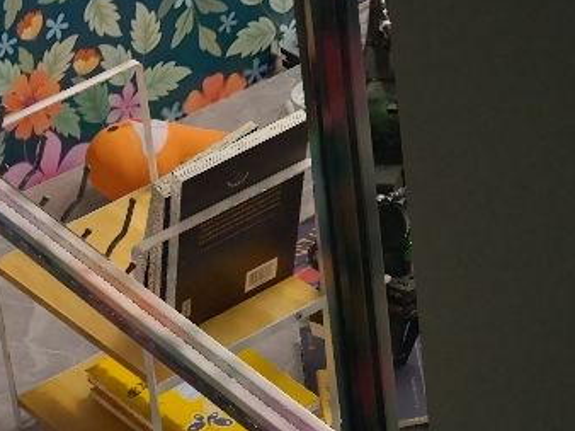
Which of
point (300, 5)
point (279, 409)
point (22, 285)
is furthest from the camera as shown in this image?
point (22, 285)

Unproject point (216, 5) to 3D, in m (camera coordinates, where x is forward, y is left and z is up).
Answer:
(3.053, 0.091, 0.268)

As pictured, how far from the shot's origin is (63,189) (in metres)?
2.875

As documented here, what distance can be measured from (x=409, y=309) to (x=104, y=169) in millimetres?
514

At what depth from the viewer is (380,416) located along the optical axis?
1.660 m

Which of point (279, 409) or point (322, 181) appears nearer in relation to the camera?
point (322, 181)

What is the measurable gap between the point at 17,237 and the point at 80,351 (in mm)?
522

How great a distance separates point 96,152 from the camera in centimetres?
277.6

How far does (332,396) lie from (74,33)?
790 millimetres

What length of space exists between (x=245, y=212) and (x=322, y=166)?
0.624 m

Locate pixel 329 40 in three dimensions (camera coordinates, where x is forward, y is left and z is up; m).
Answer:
(1.481, -0.026, 0.109)

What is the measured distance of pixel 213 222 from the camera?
7.035 ft

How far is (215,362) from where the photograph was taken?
1867 millimetres

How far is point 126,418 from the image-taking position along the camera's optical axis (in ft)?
7.868

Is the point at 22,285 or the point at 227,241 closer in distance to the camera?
the point at 227,241

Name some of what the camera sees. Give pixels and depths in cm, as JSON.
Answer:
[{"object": "wooden shelf", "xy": [55, 409], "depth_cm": 243.9}]

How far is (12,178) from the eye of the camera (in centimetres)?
296.0

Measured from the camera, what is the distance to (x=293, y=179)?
2.186 metres
